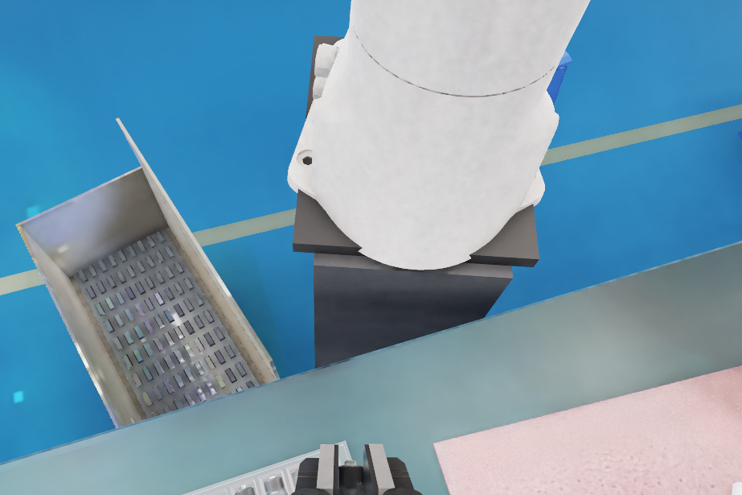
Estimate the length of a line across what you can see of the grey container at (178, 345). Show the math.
True size ≈ 15.5 cm
Edge pixels: (115, 355), (211, 306)
Apparent size = √((211 − 115)² + (355 − 306)²) = 108 px
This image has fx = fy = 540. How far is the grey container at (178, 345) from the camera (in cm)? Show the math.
Distance from the camera = focal length × true size / apparent size = 540 × 15.5 / 108 = 77.5 cm
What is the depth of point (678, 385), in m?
0.343
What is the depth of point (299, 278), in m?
1.210
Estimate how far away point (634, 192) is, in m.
1.326
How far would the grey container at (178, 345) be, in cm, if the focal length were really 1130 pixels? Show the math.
Distance from the camera = focal length × true size / apparent size = 1130 × 15.5 / 108 = 162.2 cm
